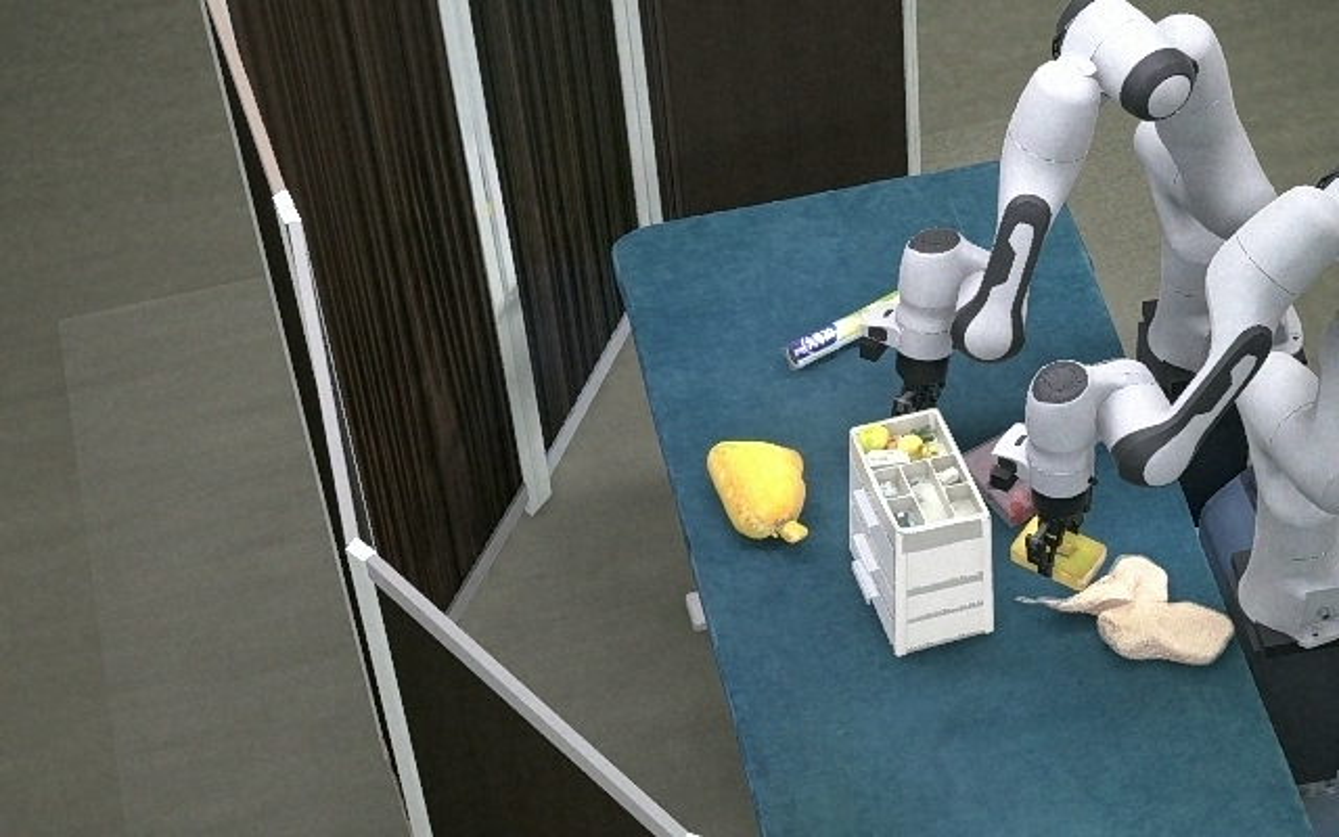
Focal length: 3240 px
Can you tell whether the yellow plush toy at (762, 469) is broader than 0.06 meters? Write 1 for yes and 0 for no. 1
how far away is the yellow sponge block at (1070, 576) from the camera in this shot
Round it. 4.3 meters, roughly.
